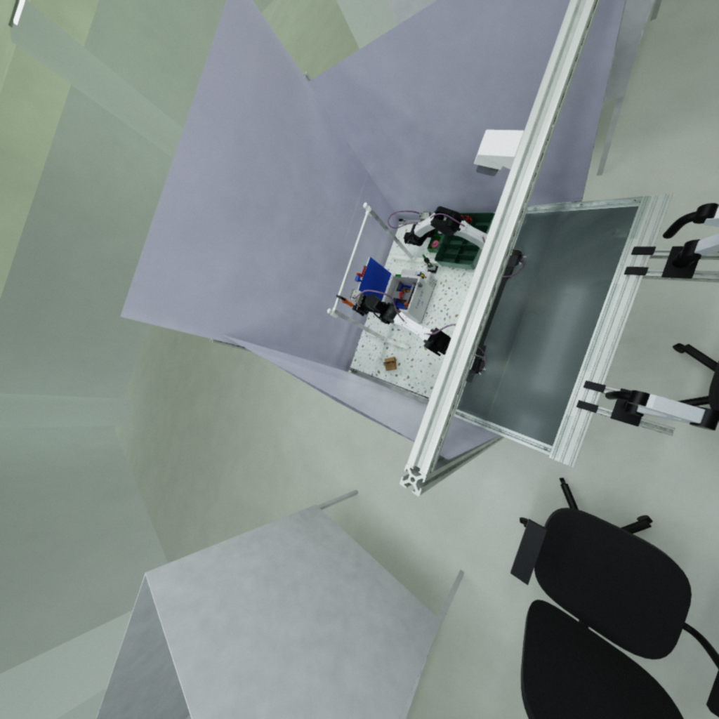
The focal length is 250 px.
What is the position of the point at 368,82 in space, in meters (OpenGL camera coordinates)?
(0.039, 1.128, -1.012)

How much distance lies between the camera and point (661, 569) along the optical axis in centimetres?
104.4

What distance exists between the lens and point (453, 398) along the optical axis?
42.8cm

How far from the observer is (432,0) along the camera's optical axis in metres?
1.251

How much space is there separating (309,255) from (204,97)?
64.5 centimetres

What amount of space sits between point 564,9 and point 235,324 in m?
1.450

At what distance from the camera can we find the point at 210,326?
106.2 centimetres

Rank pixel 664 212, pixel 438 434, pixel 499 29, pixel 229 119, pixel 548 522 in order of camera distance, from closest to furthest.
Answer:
pixel 438 434
pixel 499 29
pixel 229 119
pixel 664 212
pixel 548 522

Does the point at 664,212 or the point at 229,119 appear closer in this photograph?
the point at 229,119

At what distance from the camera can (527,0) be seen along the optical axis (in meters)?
0.681

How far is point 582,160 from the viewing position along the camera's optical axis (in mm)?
1031

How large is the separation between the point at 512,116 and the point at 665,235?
27.77 inches

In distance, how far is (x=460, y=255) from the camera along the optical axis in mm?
1449

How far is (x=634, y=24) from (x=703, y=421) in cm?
175.1

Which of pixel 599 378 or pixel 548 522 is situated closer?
pixel 599 378

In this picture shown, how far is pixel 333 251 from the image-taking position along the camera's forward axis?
4.780 feet

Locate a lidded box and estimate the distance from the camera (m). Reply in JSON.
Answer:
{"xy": [375, 272], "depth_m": 1.428}

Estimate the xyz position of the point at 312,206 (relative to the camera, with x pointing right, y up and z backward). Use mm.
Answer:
(-240, 784, -1277)
